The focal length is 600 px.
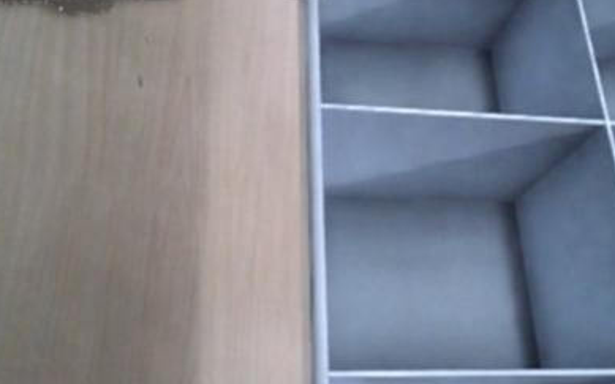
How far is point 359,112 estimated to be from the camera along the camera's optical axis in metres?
0.144

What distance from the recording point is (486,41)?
218mm

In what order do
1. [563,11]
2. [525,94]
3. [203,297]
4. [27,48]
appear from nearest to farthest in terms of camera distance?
[563,11]
[525,94]
[27,48]
[203,297]

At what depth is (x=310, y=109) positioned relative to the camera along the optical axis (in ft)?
0.377

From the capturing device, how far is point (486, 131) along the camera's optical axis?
15.3 cm

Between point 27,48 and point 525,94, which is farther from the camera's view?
point 27,48

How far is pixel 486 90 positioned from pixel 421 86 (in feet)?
0.079

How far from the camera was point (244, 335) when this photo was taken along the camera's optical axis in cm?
40.2

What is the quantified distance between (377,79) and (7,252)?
0.665 ft

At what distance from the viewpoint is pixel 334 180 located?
7.08 inches

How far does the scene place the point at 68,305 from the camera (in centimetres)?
31.2

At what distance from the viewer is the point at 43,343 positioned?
296 mm

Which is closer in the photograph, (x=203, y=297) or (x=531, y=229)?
(x=531, y=229)

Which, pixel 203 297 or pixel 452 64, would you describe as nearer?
pixel 452 64

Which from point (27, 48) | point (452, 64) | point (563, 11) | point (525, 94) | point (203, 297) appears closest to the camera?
point (563, 11)

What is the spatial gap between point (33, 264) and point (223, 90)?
203mm

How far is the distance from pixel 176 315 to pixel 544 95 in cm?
25.8

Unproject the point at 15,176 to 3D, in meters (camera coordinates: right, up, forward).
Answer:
(-0.149, 0.008, 0.309)

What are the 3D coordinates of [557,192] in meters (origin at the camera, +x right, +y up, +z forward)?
(0.072, 0.000, 0.172)

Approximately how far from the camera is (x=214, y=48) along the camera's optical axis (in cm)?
46.0

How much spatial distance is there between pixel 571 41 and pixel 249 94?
33.4 cm

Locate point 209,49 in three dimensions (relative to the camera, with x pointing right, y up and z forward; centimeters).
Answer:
(-7.3, 10.7, 45.5)

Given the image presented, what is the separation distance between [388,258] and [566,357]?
0.057 meters
